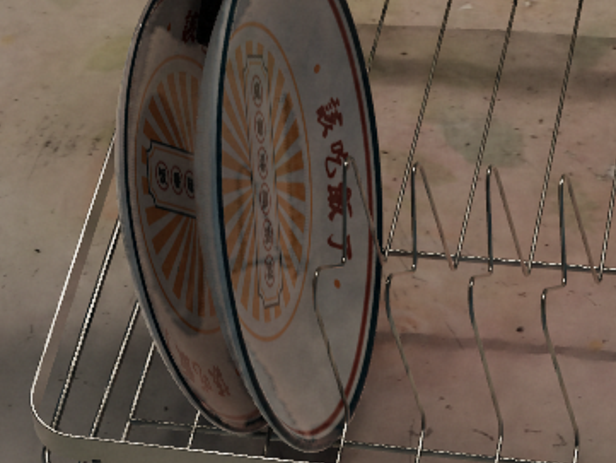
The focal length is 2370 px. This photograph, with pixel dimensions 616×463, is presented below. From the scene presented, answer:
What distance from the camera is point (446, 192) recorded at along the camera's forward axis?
1.067 metres

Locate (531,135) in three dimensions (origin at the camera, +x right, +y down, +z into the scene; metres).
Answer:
(0.102, -0.044, 1.089)

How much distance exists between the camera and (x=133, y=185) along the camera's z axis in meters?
0.881

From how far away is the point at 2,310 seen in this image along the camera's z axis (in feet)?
3.394

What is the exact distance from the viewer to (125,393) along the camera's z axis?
0.994 m

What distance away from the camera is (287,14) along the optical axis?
0.942 m

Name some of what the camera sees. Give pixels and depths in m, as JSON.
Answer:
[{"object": "metal wire dish rack", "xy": [198, 460], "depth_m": 0.823}]

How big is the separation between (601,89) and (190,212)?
0.265 m

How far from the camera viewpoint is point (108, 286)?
3.412 feet

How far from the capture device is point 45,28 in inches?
46.11

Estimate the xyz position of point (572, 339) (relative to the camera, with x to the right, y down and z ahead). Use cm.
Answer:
(11.0, 4.5, 99.9)

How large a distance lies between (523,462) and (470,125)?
22.7 centimetres

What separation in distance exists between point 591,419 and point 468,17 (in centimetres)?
26.1

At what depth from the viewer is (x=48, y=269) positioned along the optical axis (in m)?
1.050
